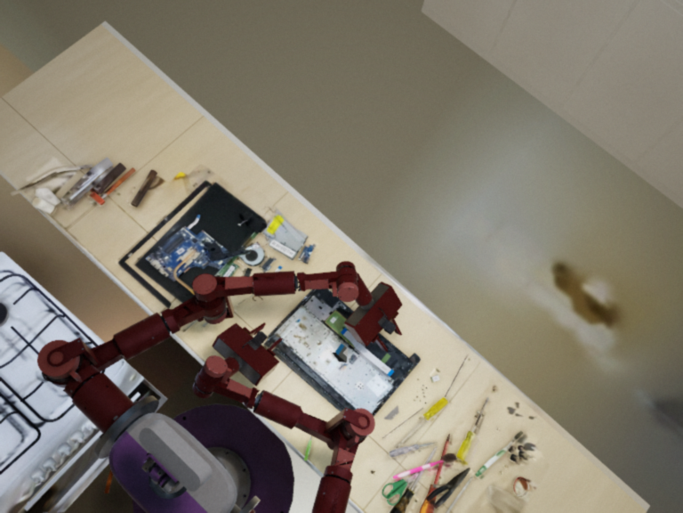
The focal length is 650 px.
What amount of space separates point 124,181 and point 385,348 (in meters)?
0.962

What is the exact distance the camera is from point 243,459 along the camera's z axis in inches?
90.76

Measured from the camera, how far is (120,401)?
148.2 centimetres

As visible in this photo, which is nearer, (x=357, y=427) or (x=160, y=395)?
(x=357, y=427)

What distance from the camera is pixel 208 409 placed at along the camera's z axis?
92.70 inches

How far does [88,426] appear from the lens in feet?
6.202

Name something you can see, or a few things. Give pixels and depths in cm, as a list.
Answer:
- green scissors (400, 485): 177.9 cm
- blue motherboard (182, 247): 196.2 cm
- black lcd panel (216, 199): 203.1 cm

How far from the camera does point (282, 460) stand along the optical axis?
2316mm

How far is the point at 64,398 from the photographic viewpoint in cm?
186.9

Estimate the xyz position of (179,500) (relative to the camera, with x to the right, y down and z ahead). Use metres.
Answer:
(-0.340, 0.509, 1.356)

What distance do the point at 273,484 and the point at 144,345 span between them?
91.8 centimetres

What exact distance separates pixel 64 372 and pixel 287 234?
0.788m

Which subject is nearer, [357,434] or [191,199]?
[357,434]

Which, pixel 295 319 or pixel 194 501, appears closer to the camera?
pixel 194 501

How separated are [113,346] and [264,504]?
95.6 centimetres

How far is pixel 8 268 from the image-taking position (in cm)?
198.7

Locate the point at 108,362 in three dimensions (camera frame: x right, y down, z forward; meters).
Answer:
(-0.576, 0.263, 1.605)

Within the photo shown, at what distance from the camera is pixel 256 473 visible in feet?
7.521
